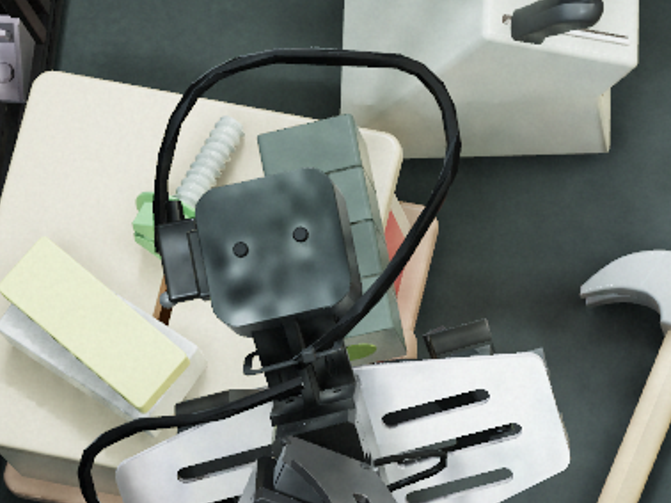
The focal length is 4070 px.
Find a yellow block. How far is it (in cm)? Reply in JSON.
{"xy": [50, 279], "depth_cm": 153.6}
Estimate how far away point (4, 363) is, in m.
1.56
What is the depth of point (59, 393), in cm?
155.7
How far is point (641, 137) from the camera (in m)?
1.67
